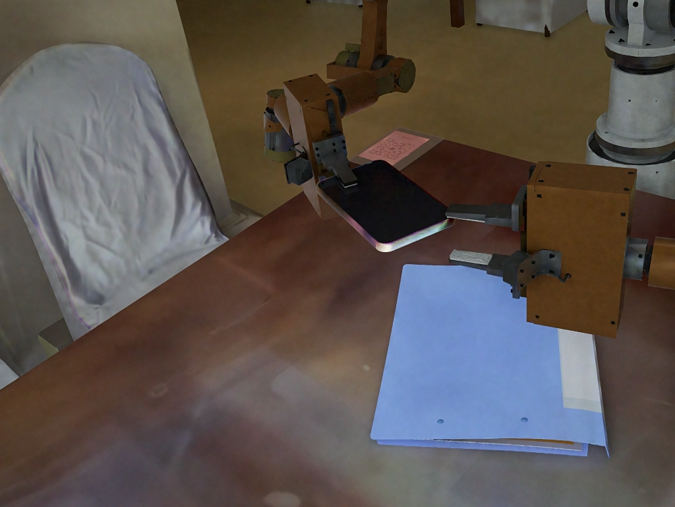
the smartphone near x=389, y=204 distance from lens: 30.1 in
point x=364, y=309 ↔ the smartphone near x=389, y=204 distance: 9.5 in
the pink rectangular card near x=399, y=138 camera range: 53.1 in
point x=364, y=309 range from camera: 38.1 in
nearer to lens (point x=599, y=236 / point x=235, y=282): point x=599, y=236
true distance the pink rectangular card near x=399, y=138 to point x=235, y=282: 18.3 in
range point x=18, y=146 to point x=241, y=498: 40.4 in
shallower of point x=461, y=342 and point x=241, y=498: point x=241, y=498
